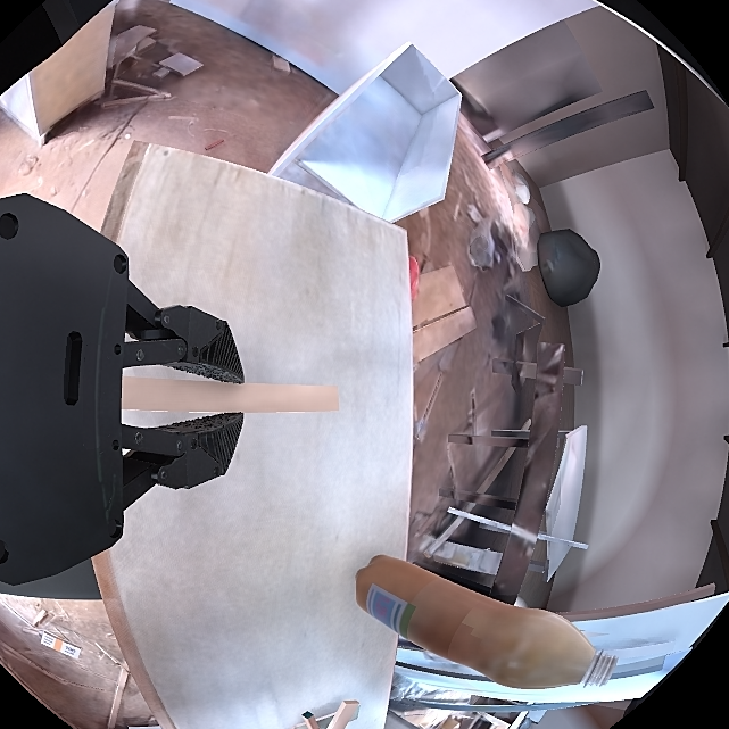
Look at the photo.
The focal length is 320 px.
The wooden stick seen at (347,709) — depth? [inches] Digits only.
10.7
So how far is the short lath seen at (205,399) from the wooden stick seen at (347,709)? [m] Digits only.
0.509
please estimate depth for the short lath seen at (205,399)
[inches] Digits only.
6.9
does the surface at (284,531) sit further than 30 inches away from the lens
No.
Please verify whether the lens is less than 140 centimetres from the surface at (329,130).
Yes.
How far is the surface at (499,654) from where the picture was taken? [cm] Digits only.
16.7
